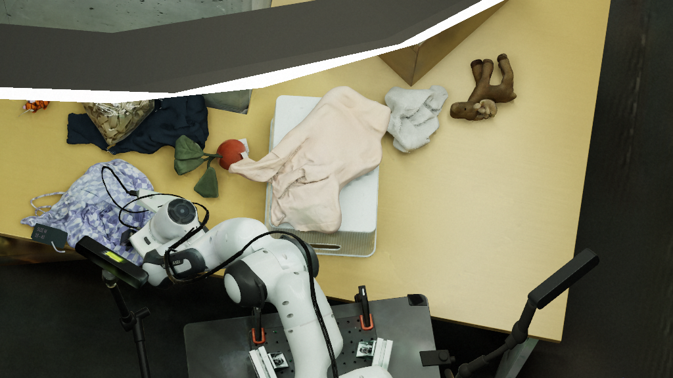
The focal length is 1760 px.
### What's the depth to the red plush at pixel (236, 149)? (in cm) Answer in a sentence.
Measured from the camera, the red plush at pixel (236, 149) is 452 cm away.

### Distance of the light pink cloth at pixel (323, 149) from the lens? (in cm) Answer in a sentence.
The distance from the camera to the light pink cloth at pixel (323, 149) is 435 cm.

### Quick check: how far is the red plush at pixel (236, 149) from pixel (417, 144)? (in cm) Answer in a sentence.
distance from the red plush at pixel (236, 149) to pixel (417, 144) is roughly 48 cm

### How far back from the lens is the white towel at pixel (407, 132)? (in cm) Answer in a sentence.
In this image, the depth of the white towel at pixel (407, 132) is roughly 461 cm.

